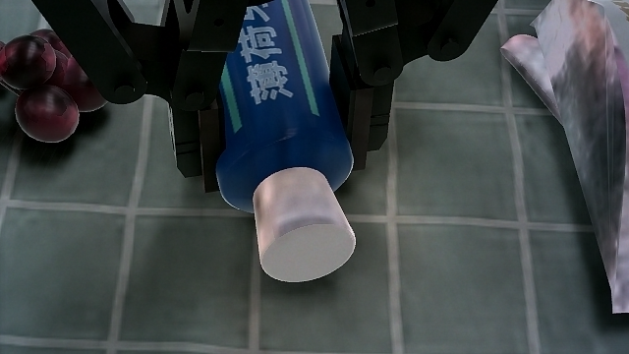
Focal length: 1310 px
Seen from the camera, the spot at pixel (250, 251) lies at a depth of 0.378 m.
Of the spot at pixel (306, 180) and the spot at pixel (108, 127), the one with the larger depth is the spot at pixel (108, 127).
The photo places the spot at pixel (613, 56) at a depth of 0.373 m.
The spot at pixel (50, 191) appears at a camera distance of 0.390 m.
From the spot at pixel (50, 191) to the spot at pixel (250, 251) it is 0.063 m.
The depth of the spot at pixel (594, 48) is 0.386 m.
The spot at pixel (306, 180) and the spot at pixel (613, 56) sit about 0.096 m from each other.
